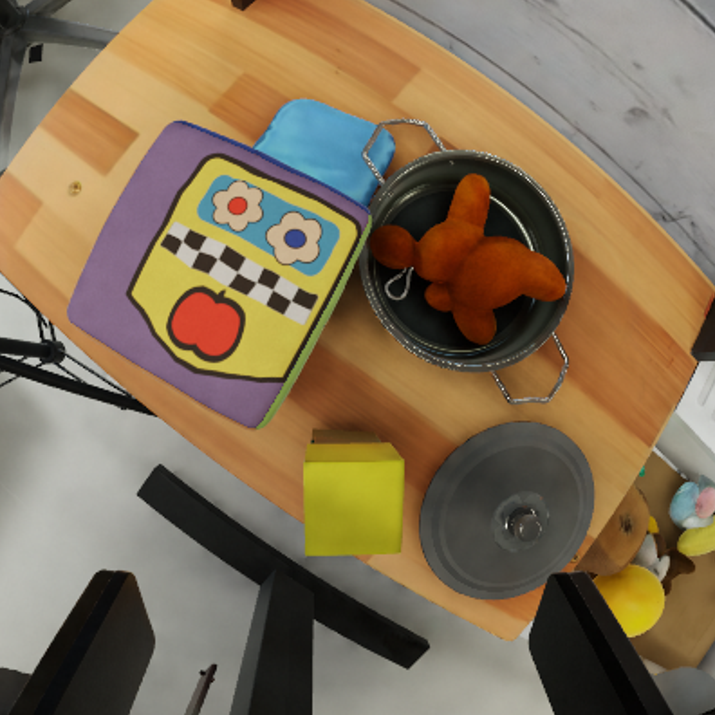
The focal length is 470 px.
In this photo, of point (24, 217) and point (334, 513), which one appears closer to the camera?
point (334, 513)

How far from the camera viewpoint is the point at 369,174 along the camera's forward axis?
0.212 meters

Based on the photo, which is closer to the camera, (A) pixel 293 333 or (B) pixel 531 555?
(A) pixel 293 333

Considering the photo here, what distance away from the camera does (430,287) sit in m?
0.208

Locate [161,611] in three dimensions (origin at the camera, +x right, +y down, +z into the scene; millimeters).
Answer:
(-373, 498, 773)

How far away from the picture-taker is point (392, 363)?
22.1 centimetres

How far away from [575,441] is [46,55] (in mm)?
1195

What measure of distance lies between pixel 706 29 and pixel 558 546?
24.6cm

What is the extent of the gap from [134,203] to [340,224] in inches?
2.61

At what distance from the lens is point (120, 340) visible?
0.134 m

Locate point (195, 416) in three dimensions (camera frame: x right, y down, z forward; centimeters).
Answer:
(-7.6, 2.8, 21.4)

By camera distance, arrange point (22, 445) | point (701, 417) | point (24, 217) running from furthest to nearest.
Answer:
1. point (22, 445)
2. point (701, 417)
3. point (24, 217)

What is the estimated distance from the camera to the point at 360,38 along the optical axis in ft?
0.716

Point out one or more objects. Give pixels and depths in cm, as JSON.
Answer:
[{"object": "small yellow cube", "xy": [358, 492], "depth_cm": 13.3}, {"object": "colourful soft cube", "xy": [237, 248], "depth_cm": 13.4}, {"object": "orange brown plush animal", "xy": [473, 269], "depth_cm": 19.3}, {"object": "gray lid", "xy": [492, 535], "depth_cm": 21.3}]

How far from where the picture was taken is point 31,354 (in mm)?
565

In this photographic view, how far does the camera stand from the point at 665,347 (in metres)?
0.233

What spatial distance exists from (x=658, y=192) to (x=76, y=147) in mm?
319

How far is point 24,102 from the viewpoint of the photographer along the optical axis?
0.736m
